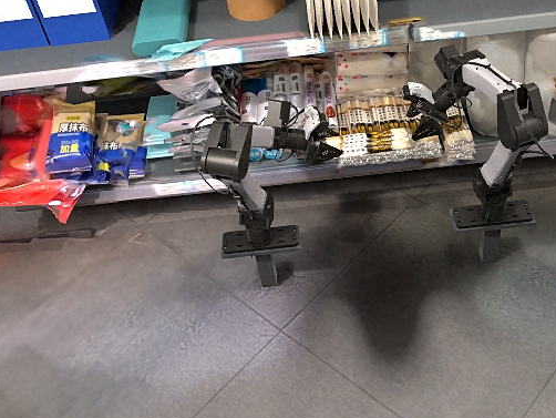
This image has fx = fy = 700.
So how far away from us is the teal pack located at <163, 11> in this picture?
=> 1.93 meters
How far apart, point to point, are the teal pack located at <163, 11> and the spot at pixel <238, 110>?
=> 0.37 meters
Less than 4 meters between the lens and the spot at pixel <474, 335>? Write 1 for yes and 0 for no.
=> 1
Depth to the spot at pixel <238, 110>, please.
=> 2.12 meters
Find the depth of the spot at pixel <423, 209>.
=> 2.13 meters
